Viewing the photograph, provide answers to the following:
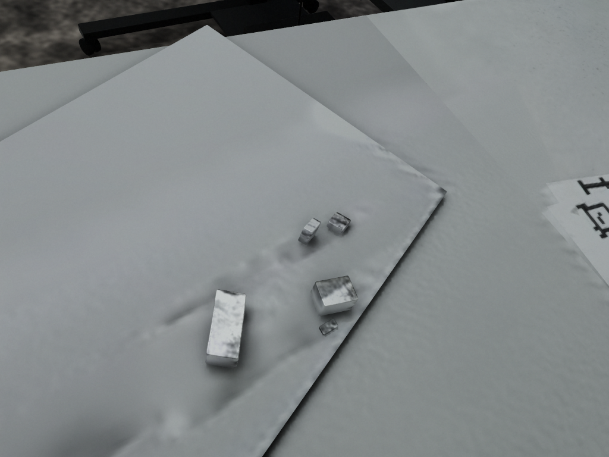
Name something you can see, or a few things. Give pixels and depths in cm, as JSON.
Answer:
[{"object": "small grey block", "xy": [340, 222], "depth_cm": 37.5}, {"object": "large grey block", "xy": [231, 319], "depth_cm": 30.1}]

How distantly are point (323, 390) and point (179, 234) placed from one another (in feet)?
0.50

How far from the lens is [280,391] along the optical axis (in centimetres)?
30.0

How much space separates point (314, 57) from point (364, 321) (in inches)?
12.01

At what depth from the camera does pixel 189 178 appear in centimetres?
37.9

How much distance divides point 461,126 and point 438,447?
0.32 meters

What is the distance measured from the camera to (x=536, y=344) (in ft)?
1.20

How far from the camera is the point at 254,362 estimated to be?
307mm

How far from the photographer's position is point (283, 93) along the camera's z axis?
457 millimetres

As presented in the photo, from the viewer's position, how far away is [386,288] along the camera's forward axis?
0.37 metres

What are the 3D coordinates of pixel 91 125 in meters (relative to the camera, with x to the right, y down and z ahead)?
(-0.177, -0.086, 0.390)

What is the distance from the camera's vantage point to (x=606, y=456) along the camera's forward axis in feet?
1.07

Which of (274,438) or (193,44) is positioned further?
(193,44)

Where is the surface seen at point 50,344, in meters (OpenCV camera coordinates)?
(-0.157, 0.071, 0.289)

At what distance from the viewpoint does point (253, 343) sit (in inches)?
12.38

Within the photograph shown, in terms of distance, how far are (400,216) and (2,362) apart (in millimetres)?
302

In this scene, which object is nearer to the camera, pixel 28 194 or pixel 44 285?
pixel 44 285

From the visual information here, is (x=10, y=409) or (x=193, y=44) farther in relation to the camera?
(x=193, y=44)
